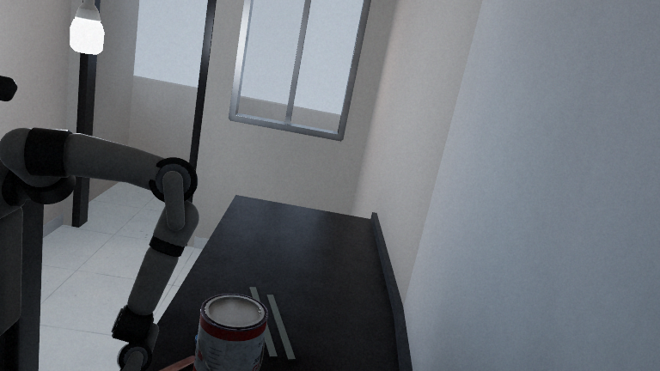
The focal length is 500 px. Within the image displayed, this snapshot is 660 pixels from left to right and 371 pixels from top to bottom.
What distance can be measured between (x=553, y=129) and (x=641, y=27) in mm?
198

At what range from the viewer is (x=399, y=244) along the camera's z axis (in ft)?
6.058

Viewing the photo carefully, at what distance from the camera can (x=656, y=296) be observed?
16.80 inches

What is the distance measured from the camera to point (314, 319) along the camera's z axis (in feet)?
4.960

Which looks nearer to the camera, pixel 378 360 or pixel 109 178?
pixel 109 178

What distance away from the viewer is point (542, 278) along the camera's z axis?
651 millimetres

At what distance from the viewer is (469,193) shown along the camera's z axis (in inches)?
42.93

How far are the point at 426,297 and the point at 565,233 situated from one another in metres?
0.731

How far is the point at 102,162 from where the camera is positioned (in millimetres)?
901

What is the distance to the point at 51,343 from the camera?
2.449 meters

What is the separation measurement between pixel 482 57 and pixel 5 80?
1.030m

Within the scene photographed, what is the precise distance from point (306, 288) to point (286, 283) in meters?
0.070

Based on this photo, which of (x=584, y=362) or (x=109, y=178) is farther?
(x=109, y=178)

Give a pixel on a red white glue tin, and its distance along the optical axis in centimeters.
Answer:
(225, 344), 101.8 centimeters

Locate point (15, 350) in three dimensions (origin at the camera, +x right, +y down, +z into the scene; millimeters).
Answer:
(-764, 401, 1208)

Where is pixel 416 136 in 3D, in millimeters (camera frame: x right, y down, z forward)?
(328, -188, 1891)

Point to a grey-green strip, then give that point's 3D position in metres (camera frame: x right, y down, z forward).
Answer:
(276, 314), at (-0.160, 0.385, 1.483)

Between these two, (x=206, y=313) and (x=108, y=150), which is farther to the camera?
(x=206, y=313)

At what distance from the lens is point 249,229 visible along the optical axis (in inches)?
81.81
